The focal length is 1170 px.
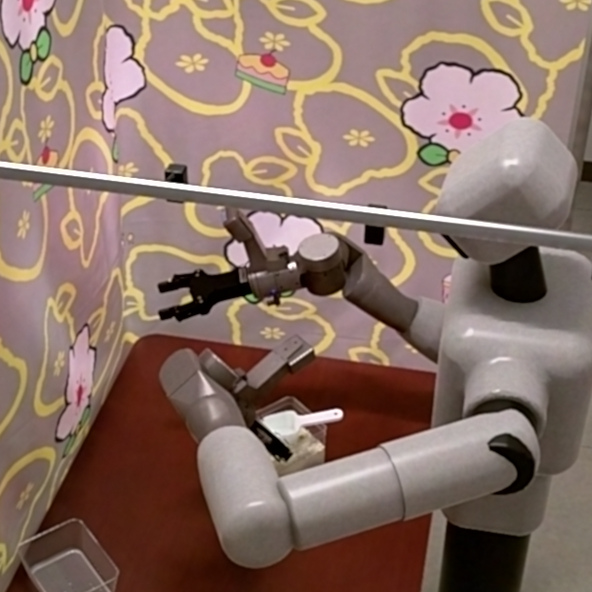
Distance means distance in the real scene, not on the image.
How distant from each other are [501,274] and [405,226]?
730 millimetres

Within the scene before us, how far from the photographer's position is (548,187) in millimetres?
1344

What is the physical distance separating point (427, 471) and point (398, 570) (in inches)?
20.43

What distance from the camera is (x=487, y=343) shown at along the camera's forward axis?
1426 mm

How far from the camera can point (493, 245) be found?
1.391 m

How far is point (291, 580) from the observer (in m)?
1.753

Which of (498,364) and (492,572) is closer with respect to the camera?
(498,364)

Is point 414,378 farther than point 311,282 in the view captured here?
Yes

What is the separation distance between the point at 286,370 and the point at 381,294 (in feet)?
0.858

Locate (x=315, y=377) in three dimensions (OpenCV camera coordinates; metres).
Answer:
(0.036, 0.149, 2.130)

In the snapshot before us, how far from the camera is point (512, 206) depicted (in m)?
1.351

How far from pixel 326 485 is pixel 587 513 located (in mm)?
1750

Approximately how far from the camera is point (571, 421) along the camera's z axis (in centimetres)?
145.8

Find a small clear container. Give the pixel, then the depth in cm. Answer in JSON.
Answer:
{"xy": [64, 554], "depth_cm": 178.9}

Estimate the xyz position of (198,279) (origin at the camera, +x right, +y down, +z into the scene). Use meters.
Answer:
(-0.156, -0.027, 1.883)

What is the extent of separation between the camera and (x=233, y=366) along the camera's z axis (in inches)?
84.71

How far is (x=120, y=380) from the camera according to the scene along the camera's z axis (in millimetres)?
2119

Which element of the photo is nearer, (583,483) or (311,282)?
(311,282)
